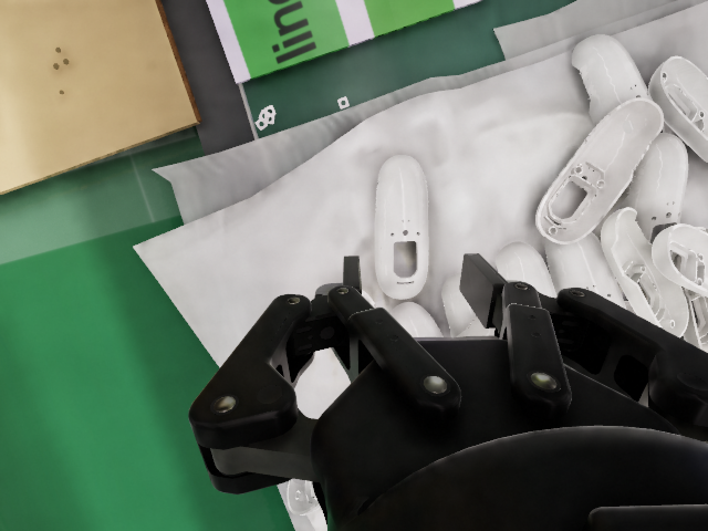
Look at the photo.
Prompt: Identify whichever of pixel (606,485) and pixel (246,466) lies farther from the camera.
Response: pixel (246,466)

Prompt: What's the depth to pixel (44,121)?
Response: approximately 8.5 inches

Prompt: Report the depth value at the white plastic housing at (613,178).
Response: approximately 8.2 inches

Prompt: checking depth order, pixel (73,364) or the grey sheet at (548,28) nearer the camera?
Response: the grey sheet at (548,28)

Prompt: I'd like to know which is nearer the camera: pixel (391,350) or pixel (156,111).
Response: pixel (391,350)

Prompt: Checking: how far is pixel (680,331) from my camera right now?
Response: approximately 8.4 inches

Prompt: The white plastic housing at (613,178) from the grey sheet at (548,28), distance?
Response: approximately 4.4 inches

